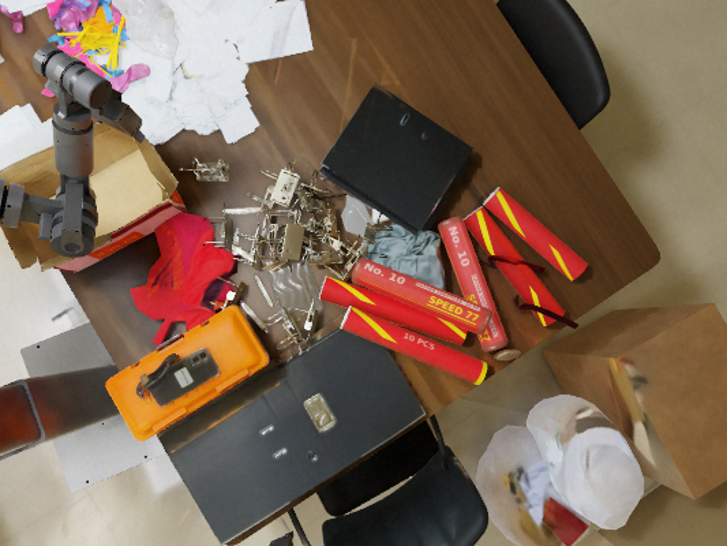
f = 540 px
**whats closer to the camera the white sack at (554, 464) or the red tube at (482, 220)
Answer in a sentence.**
Comparing the white sack at (554, 464) and the red tube at (482, 220), the smaller distance from the camera belongs to the red tube.

**Estimate the camera's range to the spot at pixel (235, 206). Answer in a sentence.**
In this image, the depth of the spot at pixel (235, 206) is roughly 1.57m.

**Is the large carton at (692, 427) set back farther from the camera than the spot at pixel (45, 152)?**
yes

**Could you estimate how far the spot at pixel (86, 144) is from the camera? Answer in a sentence.**
In camera coordinates, the spot at pixel (86, 144) has a depth of 1.05m.

**depth of the spot at pixel (101, 299)
Answer in a sentence.**
The camera is separated from the spot at pixel (101, 299) by 1.53m.

**The spot at pixel (156, 103) is how far from the camera? Answer in a sentence.**
From the lens, the spot at pixel (156, 103) is about 1.57m away.

**Work out how far the spot at pixel (308, 59) is from the camera's viewpoint. Answer in a sentence.**
The distance from the camera to the spot at pixel (308, 59) is 1.62m.

**Camera-to-spot at pixel (381, 134) range? Answer in a sentence.**
Measured from the camera, the spot at pixel (381, 134) is 1.50m away.

